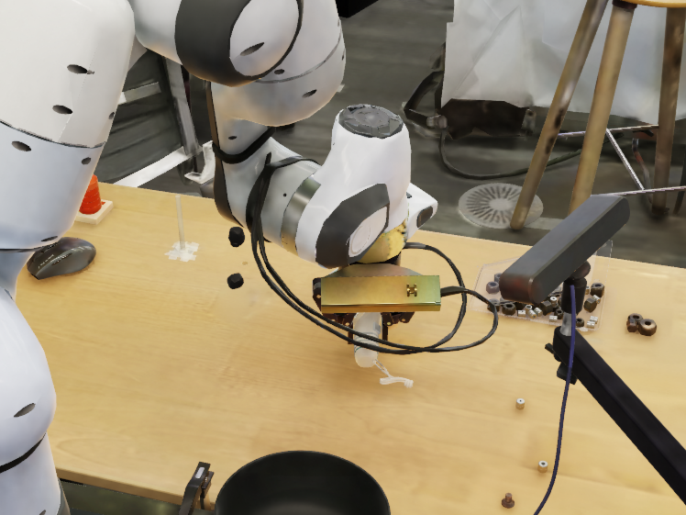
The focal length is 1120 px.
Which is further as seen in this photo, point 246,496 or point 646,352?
point 646,352

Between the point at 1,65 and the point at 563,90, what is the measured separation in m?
2.11

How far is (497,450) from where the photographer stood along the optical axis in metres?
1.34

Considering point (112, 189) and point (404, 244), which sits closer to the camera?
point (404, 244)

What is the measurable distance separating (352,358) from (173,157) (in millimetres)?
1086

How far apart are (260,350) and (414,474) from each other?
0.30 metres

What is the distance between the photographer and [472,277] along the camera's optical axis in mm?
1615

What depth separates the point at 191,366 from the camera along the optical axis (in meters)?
1.46

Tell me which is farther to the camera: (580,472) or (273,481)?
(580,472)

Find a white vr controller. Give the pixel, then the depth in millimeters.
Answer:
(359, 355), 1387 millimeters

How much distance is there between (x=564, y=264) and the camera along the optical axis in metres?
1.01

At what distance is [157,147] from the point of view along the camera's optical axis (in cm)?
243.7

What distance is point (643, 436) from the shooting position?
3.216ft

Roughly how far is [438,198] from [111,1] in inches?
95.65

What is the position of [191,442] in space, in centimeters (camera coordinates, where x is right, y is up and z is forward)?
(-18.3, -22.4, 135.0)

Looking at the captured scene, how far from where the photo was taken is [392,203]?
3.998 feet

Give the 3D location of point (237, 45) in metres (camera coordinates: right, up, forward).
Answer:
(-0.073, 0.147, 0.781)

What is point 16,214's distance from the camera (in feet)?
2.58
